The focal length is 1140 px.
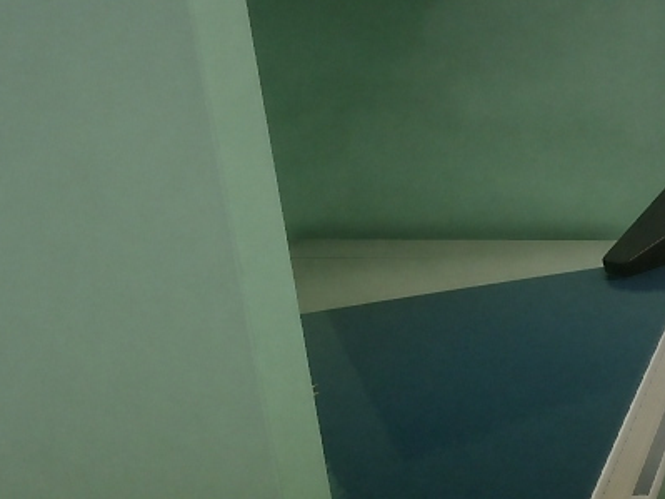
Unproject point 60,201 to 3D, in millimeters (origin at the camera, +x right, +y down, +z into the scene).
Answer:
(-34, -6, 142)

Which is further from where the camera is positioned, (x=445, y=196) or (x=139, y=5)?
(x=445, y=196)

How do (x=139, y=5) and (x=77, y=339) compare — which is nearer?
(x=139, y=5)

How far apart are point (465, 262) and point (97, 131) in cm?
32.9

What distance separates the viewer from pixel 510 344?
25.2cm

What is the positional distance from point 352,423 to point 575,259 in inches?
8.85

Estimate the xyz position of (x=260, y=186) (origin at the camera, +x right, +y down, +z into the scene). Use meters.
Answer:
(-0.009, -0.008, 0.138)

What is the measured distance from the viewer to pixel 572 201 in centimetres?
46.4

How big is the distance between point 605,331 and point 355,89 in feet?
0.874

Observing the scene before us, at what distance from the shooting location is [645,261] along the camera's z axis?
27.4cm

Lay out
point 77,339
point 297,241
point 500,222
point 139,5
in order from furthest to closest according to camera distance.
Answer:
point 297,241 → point 500,222 → point 77,339 → point 139,5

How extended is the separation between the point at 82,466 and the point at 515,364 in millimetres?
111

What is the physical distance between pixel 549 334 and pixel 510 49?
0.227 meters

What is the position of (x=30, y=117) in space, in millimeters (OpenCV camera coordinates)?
(-37, -16, 139)

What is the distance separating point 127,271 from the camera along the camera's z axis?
0.141 m

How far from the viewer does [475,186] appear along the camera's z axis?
48.1cm

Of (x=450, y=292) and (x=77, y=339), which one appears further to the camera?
(x=450, y=292)

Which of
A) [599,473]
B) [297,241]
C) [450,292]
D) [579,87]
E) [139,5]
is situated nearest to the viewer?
[139,5]

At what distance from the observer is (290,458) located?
0.473 ft

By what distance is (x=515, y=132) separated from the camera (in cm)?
46.5

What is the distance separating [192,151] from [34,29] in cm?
2.4

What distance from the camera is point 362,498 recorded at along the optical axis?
20.0cm

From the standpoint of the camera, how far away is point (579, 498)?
177 mm
